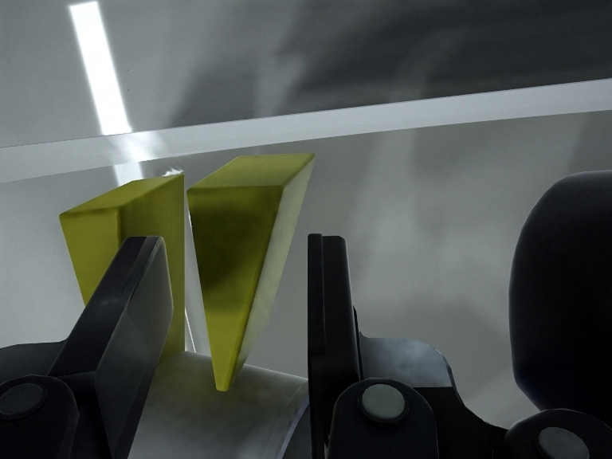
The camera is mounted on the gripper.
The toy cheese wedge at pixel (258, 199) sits 97 mm from the camera.
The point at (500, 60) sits 112 mm from the camera.
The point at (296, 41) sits 120 mm from the camera.
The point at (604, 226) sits 80 mm from the camera.
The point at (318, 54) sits 120 mm from the camera.
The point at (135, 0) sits 125 mm from the camera.
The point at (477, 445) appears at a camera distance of 61 mm.
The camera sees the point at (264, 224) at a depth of 99 mm.
